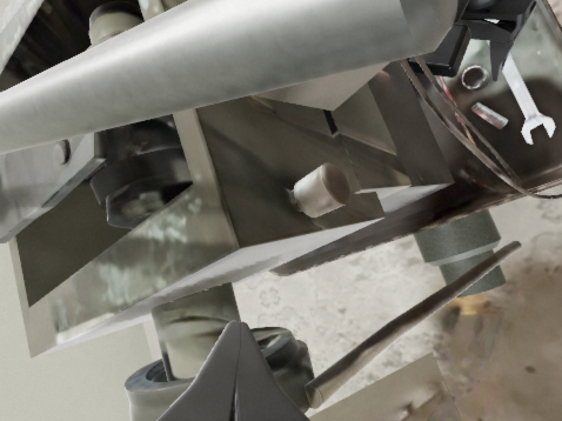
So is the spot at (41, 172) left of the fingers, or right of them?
left
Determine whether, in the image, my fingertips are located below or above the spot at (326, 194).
below
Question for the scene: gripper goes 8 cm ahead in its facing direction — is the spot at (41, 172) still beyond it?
yes
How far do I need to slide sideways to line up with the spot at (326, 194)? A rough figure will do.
right 4 cm
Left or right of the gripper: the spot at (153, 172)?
left
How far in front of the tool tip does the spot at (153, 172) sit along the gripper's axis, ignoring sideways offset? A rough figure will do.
~19 cm
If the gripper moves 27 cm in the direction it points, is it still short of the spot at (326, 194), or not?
no
